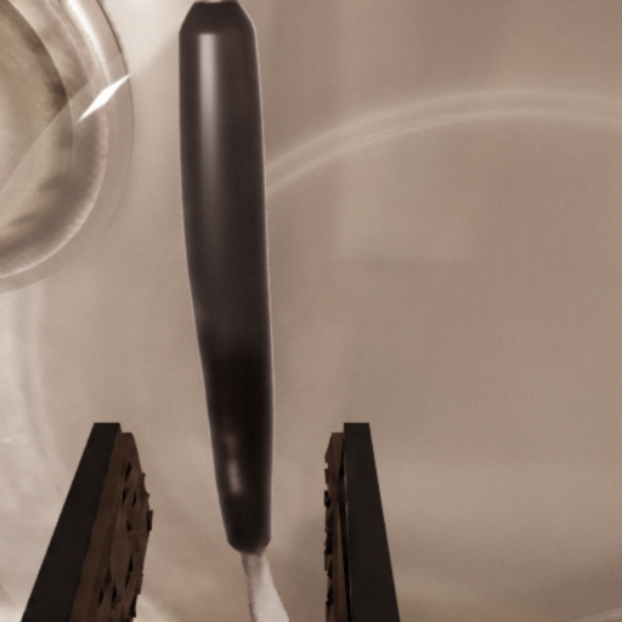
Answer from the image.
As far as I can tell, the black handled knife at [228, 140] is 112 mm from the camera.
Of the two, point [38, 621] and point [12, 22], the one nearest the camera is point [38, 621].
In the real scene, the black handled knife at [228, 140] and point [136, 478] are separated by 56 mm, point to point.
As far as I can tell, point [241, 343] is 131 mm from the camera.
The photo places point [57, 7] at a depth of 132 mm.
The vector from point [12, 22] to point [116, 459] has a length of 79 mm.
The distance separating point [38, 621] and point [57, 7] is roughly 101 mm.
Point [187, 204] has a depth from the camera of 119 mm.
